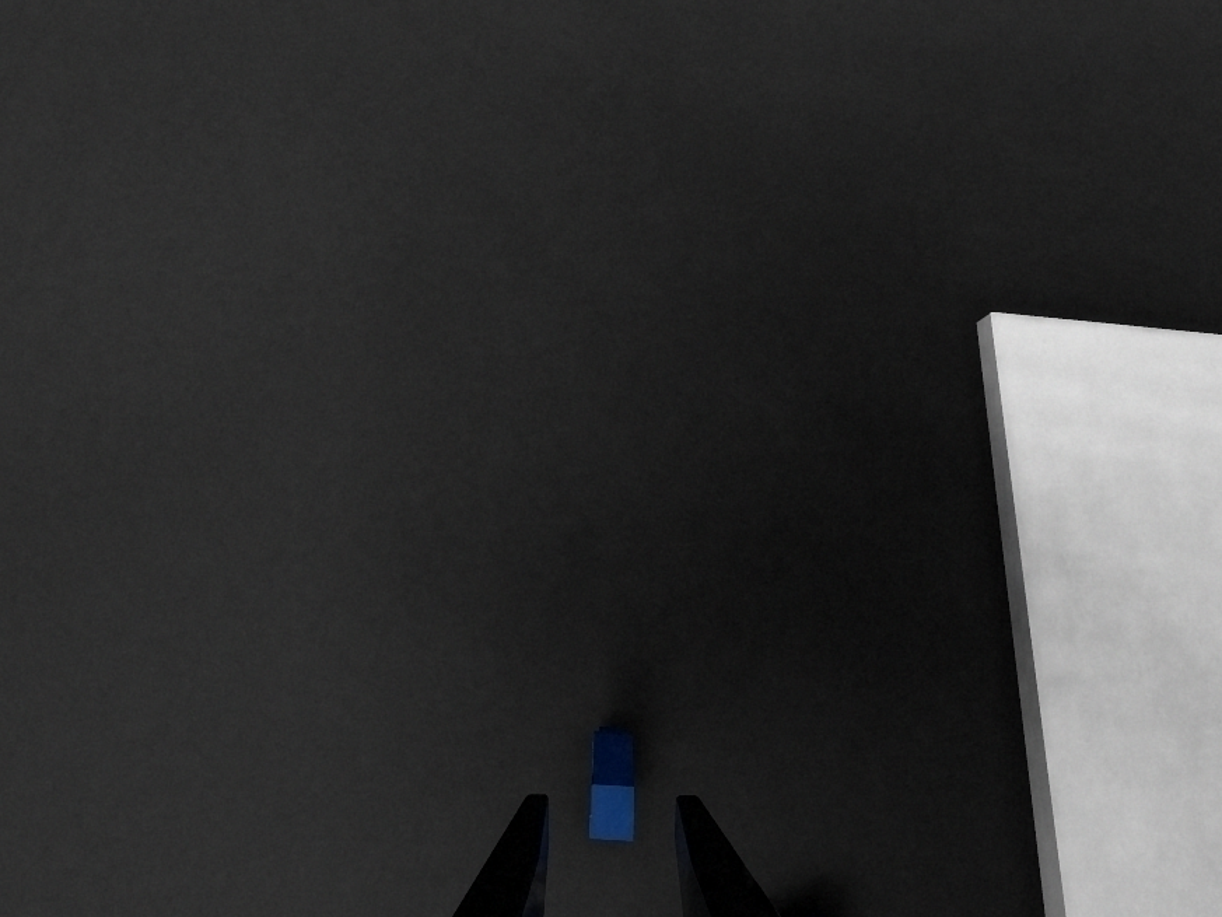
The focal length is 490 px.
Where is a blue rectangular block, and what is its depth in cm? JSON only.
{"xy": [615, 807], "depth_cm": 10.3}
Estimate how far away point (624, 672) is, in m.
0.135
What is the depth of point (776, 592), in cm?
14.1
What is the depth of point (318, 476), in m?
0.150
